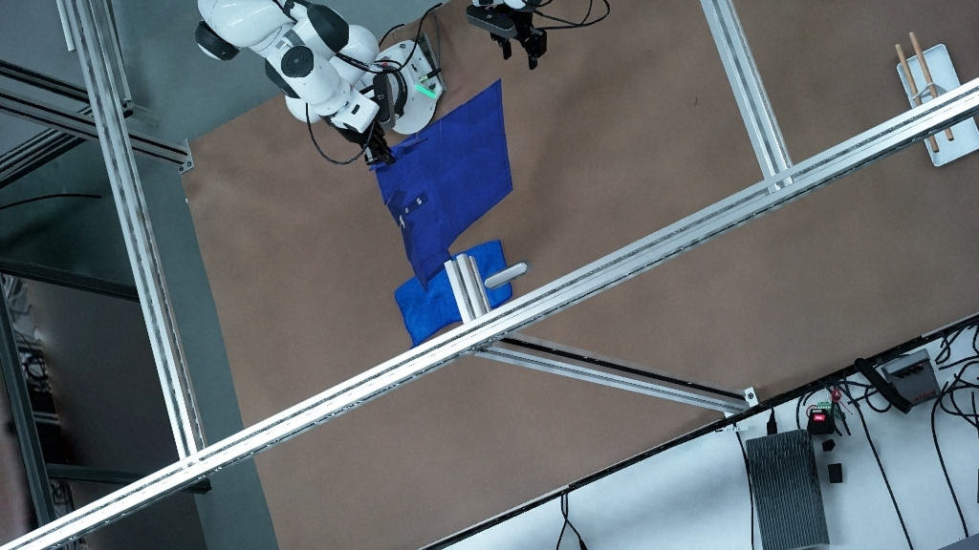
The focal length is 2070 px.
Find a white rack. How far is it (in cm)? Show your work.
Pixel: (918, 73)
Endpoints: (899, 74), (949, 55)
Size in pixels = √((949 − 899)² + (74 − 55)²) = 53 px
True size ≈ 11.1 cm
Depth = focal length × true size ÷ size in pixels = 2070 × 11.1 ÷ 53 = 433.5 cm
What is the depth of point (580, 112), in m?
4.699
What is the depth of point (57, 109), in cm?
481.5
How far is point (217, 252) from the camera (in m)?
5.151
